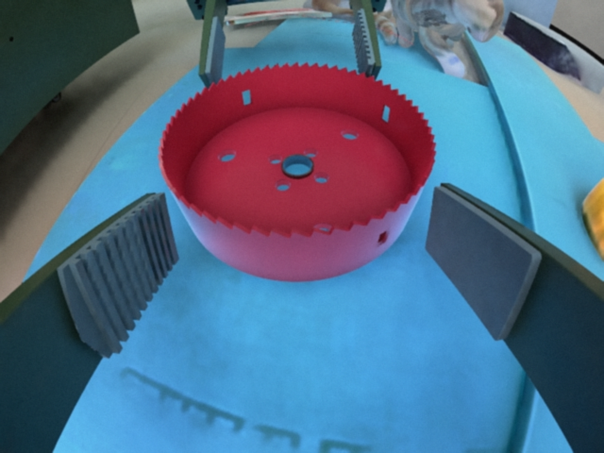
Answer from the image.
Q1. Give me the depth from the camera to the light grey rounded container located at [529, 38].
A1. 16.1 inches

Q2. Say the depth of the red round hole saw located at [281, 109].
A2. 6.4 inches

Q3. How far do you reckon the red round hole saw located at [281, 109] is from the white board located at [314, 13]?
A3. 12.8 inches

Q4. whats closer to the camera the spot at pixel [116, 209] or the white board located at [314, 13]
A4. the spot at pixel [116, 209]

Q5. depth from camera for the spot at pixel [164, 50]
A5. 12.9 inches

